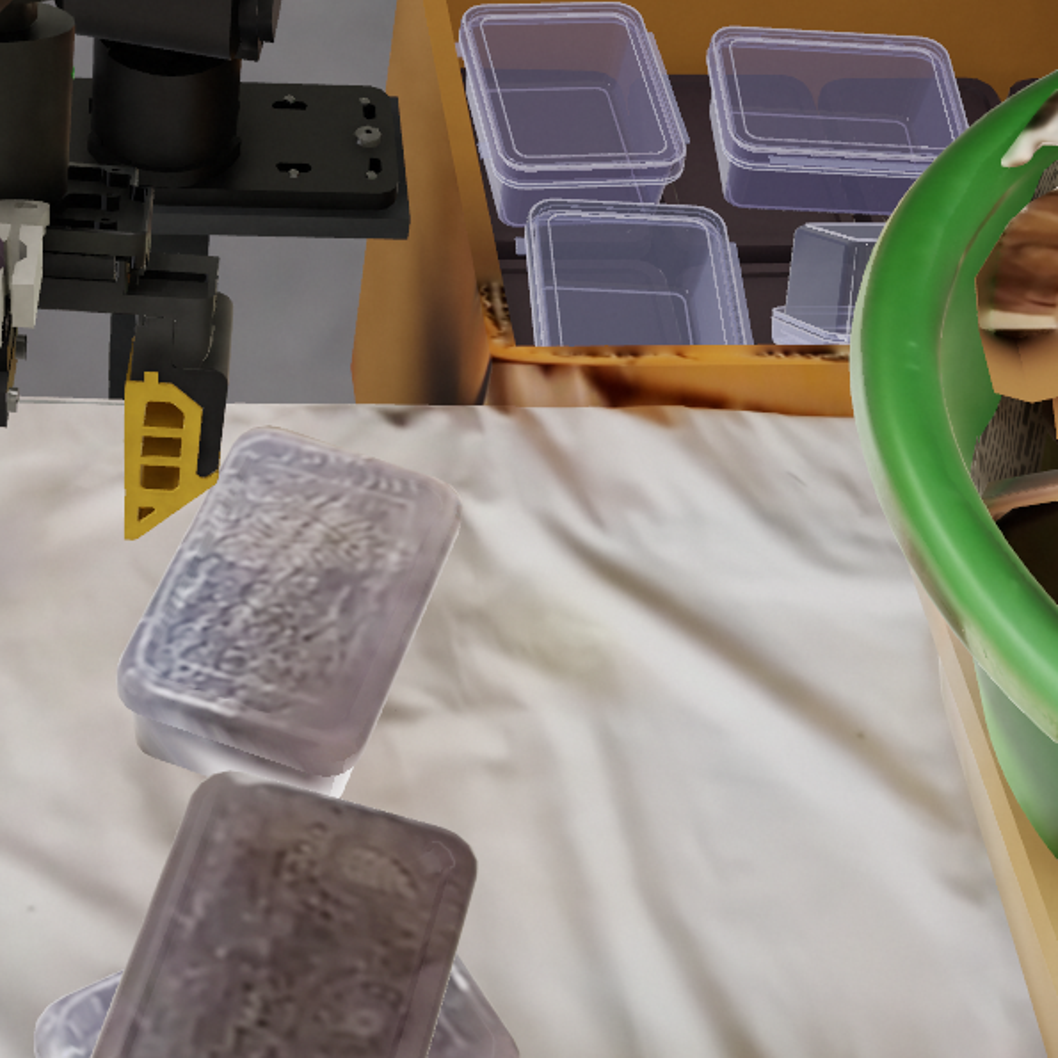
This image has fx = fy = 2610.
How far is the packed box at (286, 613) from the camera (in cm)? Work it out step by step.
Actual size ~ 9.1 cm
Opposite edges: (169, 563), (401, 663)
Size in the image = sqrt((401 - 169)**2 + (663 - 563)**2) = 253 px
Depth = focal length * actual size / size in the image = 2610 * 9.1 / 253 = 93.9 cm
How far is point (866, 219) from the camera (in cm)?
125.7
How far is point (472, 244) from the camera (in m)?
1.101
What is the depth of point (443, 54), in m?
1.187
